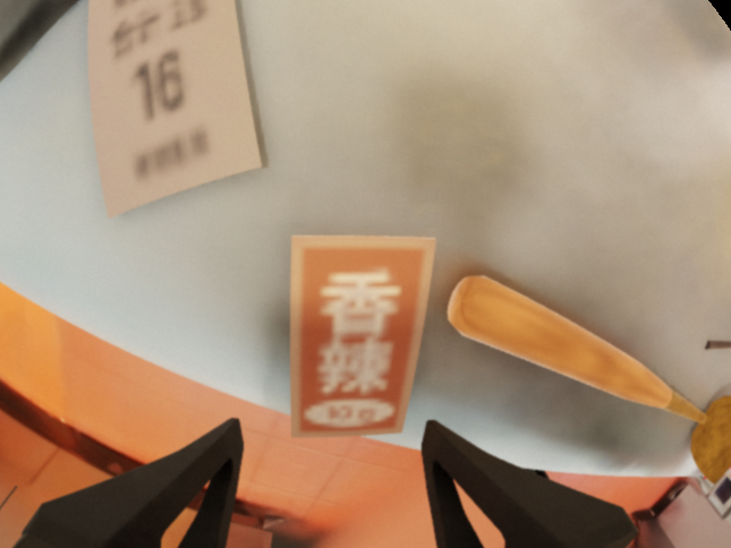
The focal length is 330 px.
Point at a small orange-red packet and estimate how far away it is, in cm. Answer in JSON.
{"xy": [333, 305], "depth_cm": 11.4}
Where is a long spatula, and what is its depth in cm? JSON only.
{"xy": [502, 324], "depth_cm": 9.3}
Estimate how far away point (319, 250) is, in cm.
10.8
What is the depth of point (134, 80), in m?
0.084
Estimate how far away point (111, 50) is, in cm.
7.8
